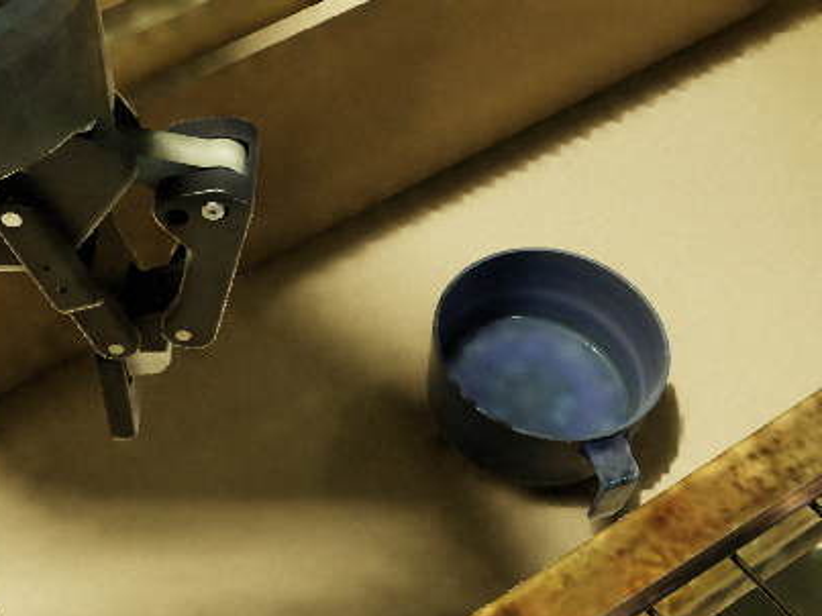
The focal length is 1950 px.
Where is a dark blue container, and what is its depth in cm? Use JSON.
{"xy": [521, 370], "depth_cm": 92.4}
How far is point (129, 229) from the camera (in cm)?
86.1
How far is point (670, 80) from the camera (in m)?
1.036
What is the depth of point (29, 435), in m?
0.893
